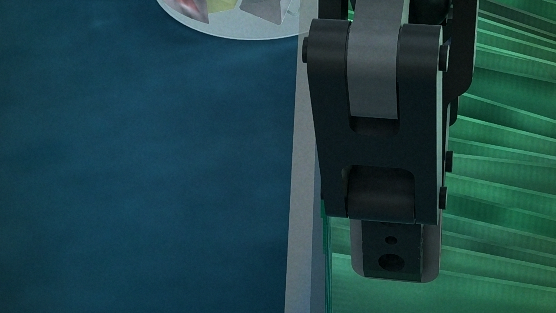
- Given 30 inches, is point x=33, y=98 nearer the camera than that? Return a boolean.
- True
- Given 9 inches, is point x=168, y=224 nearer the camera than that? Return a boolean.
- False
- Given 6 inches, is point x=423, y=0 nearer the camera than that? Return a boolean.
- False
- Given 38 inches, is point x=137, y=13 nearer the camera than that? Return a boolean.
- True
